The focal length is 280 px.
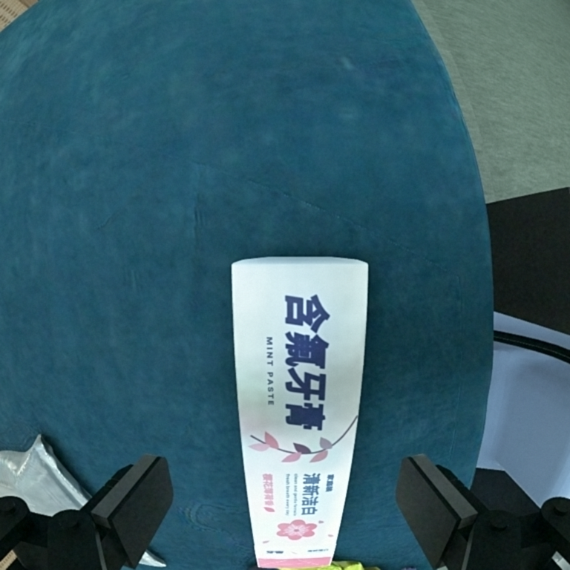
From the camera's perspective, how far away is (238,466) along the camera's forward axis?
0.542 ft

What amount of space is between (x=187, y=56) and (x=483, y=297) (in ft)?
0.84

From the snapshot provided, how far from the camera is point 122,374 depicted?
0.516 feet

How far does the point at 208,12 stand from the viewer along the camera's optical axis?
129mm

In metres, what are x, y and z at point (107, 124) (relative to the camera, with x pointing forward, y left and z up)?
(0.139, 0.119, 0.108)

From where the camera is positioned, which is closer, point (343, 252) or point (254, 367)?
point (254, 367)

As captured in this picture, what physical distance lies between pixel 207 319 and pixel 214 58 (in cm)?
16.7

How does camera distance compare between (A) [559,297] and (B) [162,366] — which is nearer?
(B) [162,366]

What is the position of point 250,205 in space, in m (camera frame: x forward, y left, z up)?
(0.147, 0.019, 0.043)

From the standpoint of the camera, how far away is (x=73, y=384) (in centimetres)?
15.9

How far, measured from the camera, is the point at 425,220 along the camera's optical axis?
0.15m

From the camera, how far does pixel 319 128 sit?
0.14m

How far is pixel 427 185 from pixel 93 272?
0.21 metres

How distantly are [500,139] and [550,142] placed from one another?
1.368ft

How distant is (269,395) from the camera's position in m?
0.12

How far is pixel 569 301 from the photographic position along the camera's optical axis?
16.6cm
